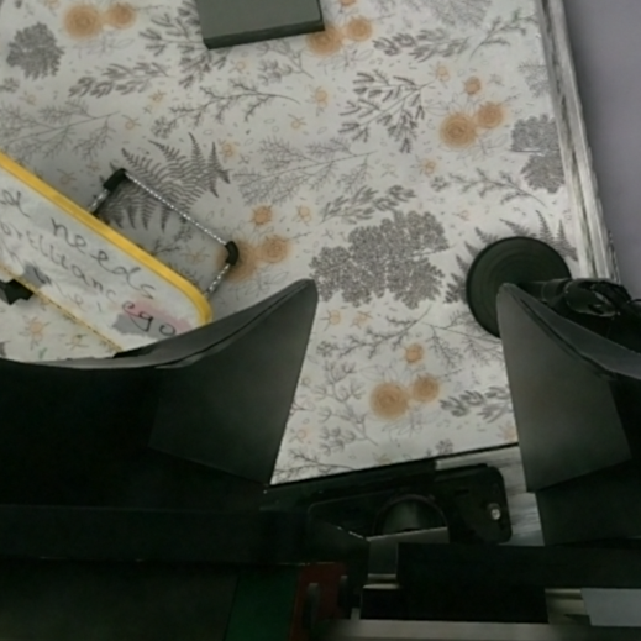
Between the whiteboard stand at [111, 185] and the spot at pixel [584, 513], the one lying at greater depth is the whiteboard stand at [111, 185].
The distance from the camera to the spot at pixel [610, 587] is 58 mm.
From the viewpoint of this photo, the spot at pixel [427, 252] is 387 mm away.
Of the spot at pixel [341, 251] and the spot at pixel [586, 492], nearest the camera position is the spot at pixel [586, 492].
